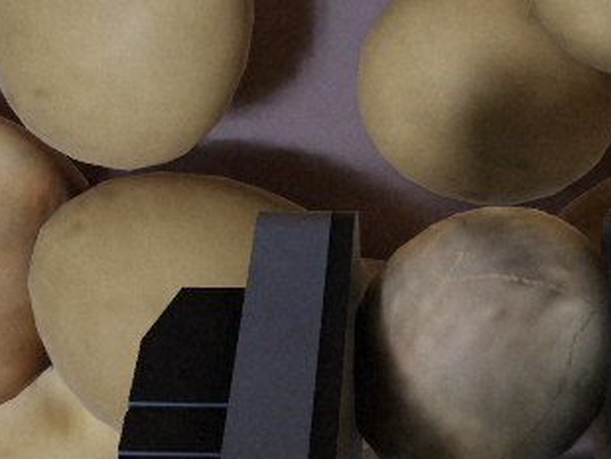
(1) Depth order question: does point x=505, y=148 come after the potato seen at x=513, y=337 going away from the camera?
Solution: yes
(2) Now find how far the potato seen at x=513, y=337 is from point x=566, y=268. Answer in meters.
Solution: Somewhere around 0.006m.
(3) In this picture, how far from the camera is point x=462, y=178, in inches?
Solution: It's 7.5in away.
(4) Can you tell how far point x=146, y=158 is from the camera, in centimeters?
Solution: That's 18.5cm.
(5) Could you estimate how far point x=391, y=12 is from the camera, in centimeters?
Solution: I'd say 19.3cm.
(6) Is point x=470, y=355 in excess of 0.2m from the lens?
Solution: no
